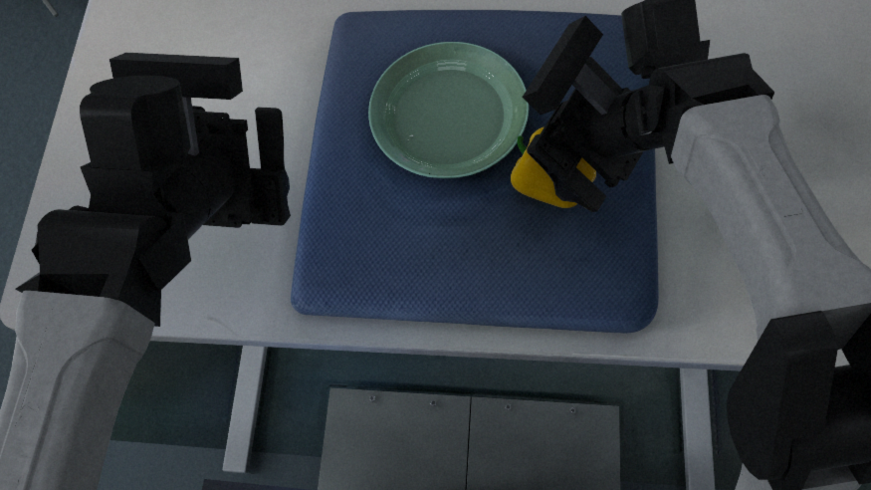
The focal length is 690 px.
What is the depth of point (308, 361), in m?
1.765
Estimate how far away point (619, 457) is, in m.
1.567
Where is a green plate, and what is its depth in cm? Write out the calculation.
Pixel: (455, 107)
Opposite edges: (368, 110), (528, 110)
Size in pixels = 528 - 368 = 160 px
Real size ≈ 20.1 cm
Distance = focal length * real size / size in pixels = 690 * 20.1 / 160 = 86.7 cm
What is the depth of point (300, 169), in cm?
94.0
